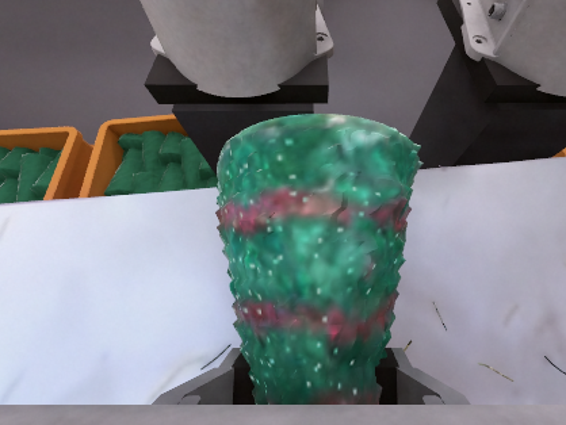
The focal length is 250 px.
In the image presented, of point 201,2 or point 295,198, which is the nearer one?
point 295,198

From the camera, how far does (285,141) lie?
0.301ft

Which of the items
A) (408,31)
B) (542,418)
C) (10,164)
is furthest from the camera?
(408,31)

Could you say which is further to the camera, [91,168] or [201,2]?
[91,168]

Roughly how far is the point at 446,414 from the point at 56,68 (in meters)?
2.024

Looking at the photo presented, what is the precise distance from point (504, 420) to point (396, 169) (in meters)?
0.077

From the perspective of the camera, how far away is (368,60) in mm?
1271

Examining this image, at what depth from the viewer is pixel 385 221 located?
92 mm

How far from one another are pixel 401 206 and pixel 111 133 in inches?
39.38

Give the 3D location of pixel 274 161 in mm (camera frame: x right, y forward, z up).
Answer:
(0, 94, 20)

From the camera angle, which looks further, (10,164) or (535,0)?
(10,164)

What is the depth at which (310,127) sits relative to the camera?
8.9cm

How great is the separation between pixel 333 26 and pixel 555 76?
163.3cm

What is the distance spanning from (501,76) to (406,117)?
104.1 cm

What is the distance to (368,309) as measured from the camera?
0.095 meters

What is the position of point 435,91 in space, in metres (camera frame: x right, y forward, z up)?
(0.255, 0.345, 0.199)

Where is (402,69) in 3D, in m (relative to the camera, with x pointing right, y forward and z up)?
(0.697, 1.213, 0.813)

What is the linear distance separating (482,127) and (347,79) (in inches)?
46.60

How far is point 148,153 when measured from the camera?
887 millimetres

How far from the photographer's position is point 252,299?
103 millimetres

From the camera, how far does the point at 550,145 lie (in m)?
0.257

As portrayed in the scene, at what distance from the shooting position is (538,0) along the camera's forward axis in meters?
0.155

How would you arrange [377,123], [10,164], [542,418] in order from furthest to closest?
[10,164] > [377,123] > [542,418]
